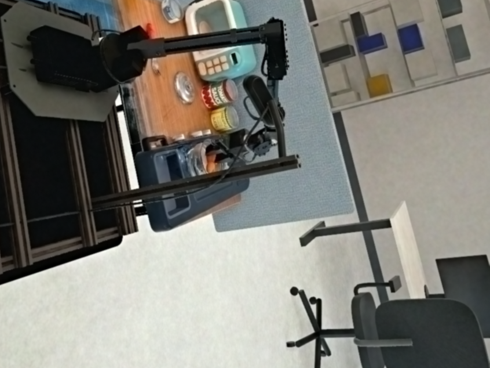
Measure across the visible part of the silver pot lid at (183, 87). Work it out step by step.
Actual size ≈ 9.4 cm
Edge pixels: (178, 71), (189, 104)
Size in pixels = √((189 − 178)² + (104 − 71)²) = 35 px
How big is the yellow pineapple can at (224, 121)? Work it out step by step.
Actual size ≈ 6.5 cm
Edge pixels: (221, 108), (227, 129)
Size in pixels = √((227 − 221)² + (129 − 108)²) = 22 px
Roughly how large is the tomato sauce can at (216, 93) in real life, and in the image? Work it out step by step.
Actual size ≈ 10.6 cm
Edge pixels: (202, 99), (236, 87)
Size in pixels = √((236 − 202)² + (99 − 87)²) = 36 px
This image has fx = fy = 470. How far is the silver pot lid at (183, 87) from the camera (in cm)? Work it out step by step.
Distance = focal length × actual size / size in pixels = 470 × 9.4 / 35 = 126.2 cm
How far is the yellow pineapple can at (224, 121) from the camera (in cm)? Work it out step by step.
Distance = focal length × actual size / size in pixels = 470 × 6.5 / 22 = 138.9 cm
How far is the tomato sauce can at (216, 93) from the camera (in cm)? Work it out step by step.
Distance = focal length × actual size / size in pixels = 470 × 10.6 / 36 = 138.4 cm
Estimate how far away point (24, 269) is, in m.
0.744
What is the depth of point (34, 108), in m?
0.753
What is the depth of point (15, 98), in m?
0.810
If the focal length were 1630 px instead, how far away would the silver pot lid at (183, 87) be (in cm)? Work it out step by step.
Distance = focal length × actual size / size in pixels = 1630 × 9.4 / 35 = 437.8 cm
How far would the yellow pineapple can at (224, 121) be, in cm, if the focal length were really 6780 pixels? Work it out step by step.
Distance = focal length × actual size / size in pixels = 6780 × 6.5 / 22 = 2003.2 cm
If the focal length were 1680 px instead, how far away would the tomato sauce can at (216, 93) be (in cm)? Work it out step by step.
Distance = focal length × actual size / size in pixels = 1680 × 10.6 / 36 = 494.7 cm
